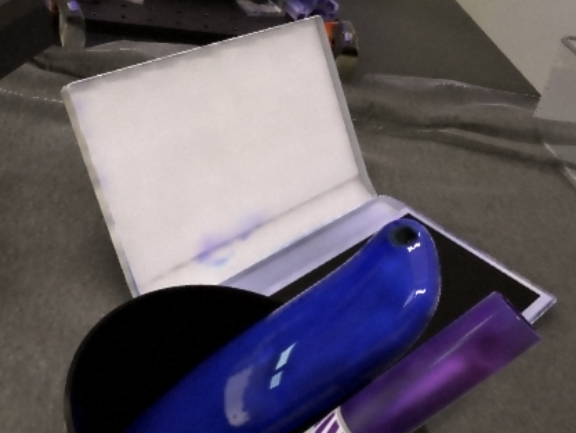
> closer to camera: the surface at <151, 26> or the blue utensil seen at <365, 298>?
The blue utensil seen at <365, 298>.
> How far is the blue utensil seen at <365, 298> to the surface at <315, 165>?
Roughly 25.0 centimetres.
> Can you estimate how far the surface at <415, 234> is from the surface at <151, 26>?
Roughly 44.5 centimetres.
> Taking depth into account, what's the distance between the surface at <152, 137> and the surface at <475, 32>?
Roughly 50.1 centimetres.
